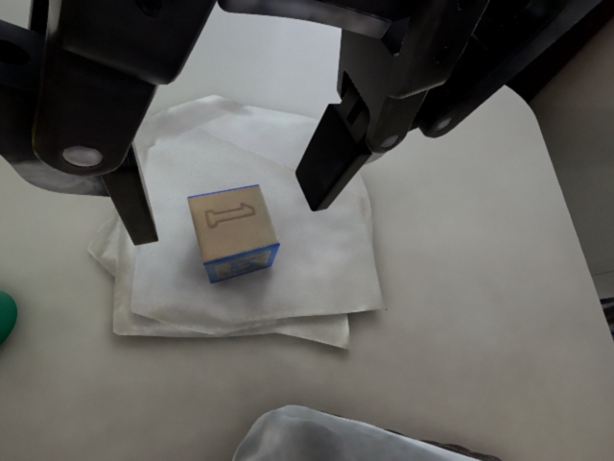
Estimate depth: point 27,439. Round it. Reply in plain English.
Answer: 9 cm or so.
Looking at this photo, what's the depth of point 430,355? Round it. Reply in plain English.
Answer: About 14 cm from the camera.
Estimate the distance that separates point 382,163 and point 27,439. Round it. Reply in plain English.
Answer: Around 21 cm.
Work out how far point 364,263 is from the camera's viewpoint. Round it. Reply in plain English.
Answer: Around 15 cm.
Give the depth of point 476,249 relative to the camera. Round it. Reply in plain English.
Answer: It's 18 cm away.
